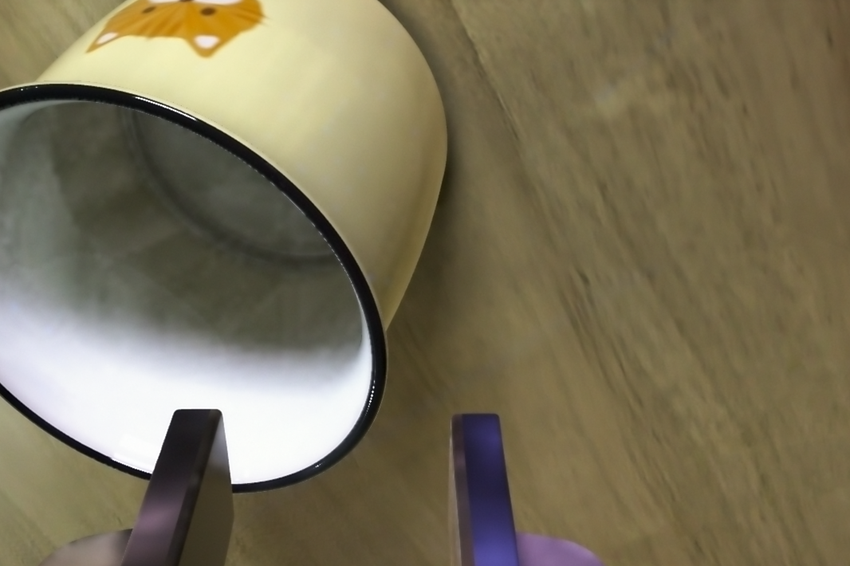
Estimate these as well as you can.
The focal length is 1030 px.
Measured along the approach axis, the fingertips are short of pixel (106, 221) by 4.2in.
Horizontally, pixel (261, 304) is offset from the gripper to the left.
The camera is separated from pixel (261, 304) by 10.5in.
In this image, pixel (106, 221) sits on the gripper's left.
